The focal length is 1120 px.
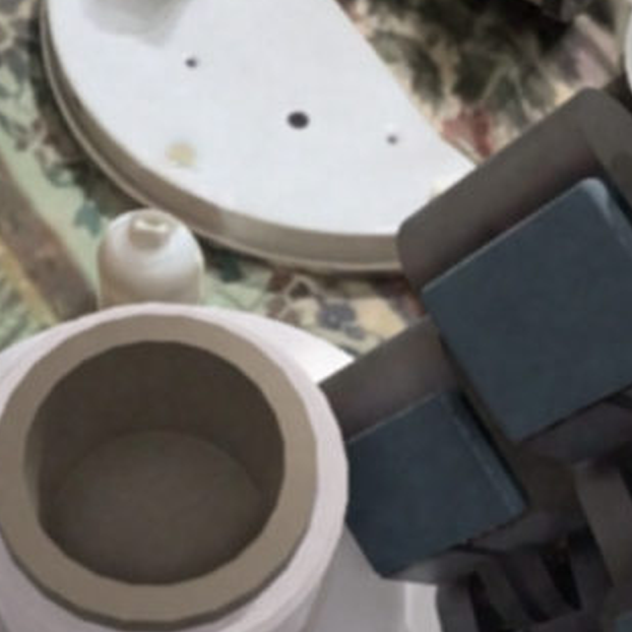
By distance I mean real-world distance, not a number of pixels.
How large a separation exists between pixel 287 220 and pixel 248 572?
34.2cm

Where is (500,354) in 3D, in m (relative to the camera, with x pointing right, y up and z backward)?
(0.018, -0.004, -0.112)

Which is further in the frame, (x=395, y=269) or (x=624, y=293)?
(x=395, y=269)

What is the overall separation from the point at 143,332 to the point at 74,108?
0.38 m

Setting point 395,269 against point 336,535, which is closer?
point 336,535

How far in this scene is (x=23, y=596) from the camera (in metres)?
0.11

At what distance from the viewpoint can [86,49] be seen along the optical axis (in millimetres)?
473

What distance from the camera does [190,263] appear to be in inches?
15.47

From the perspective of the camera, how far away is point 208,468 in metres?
0.14

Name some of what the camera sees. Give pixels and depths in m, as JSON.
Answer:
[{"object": "white fixture plate", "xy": [216, 49], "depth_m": 0.481}]

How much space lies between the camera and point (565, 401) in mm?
109

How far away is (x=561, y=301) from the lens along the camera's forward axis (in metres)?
0.11

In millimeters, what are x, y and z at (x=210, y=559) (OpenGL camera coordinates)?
(-13, -29, -133)

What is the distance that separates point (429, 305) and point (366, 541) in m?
0.04

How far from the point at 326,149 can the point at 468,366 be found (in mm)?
356

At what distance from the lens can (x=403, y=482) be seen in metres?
0.13

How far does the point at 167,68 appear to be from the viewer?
473 millimetres
